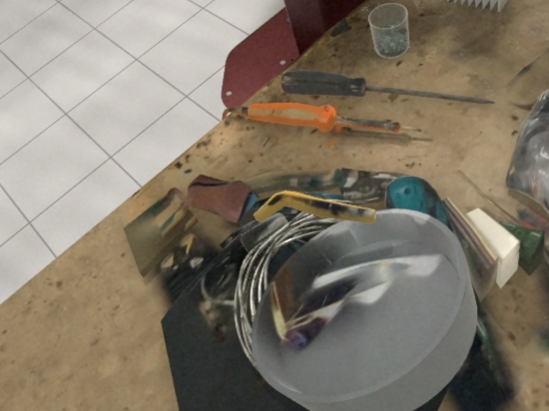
how far away is the reddish-brown angular block at pixel (213, 197) from the camera in this shot
Answer in cm.
71.0
Please estimate how far the orange soldering iron at pixel (327, 114) lies from the spot at pixel (265, 119). Answer in cm.
8.3
Please report the distance between the lens and the grey plastic tub at pixel (343, 350). Answer in cm.
50.2
Looking at this photo, what's the depth of the orange soldering iron at pixel (327, 114) in cm?
73.6
